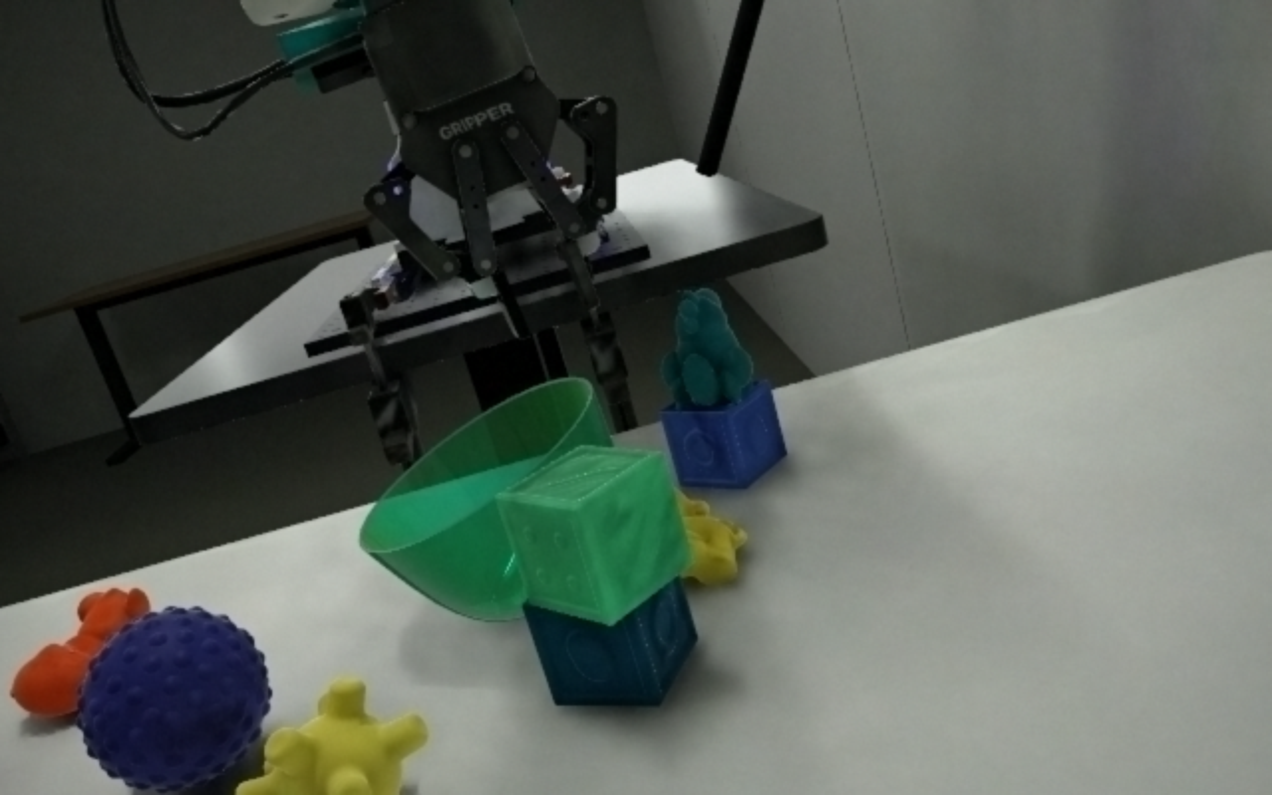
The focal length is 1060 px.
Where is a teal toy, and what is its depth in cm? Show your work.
Pixel: (710, 346)
Endpoints: (696, 292), (712, 407)
Size in pixels = √((712 - 696)² + (407 - 292)²) = 116 px
Actual size ≈ 7.2 cm
Depth = focal length × actual size / size in pixels = 1060 × 7.2 / 116 = 65.8 cm
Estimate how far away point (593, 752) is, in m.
0.450
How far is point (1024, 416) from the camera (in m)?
0.662
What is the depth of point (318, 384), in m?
0.869
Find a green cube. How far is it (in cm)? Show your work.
Pixel: (561, 519)
Endpoints: (517, 562), (679, 507)
Size in pixels = √((679 - 517)² + (562 - 507)²) = 171 px
Actual size ≈ 7.4 cm
Depth = focal length × actual size / size in pixels = 1060 × 7.4 / 171 = 45.9 cm
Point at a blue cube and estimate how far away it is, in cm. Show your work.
Pixel: (740, 438)
Endpoints: (672, 456), (780, 426)
Size in pixels = √((780 - 672)² + (456 - 426)²) = 112 px
Actual size ≈ 7.4 cm
Depth = focal length × actual size / size in pixels = 1060 × 7.4 / 112 = 70.0 cm
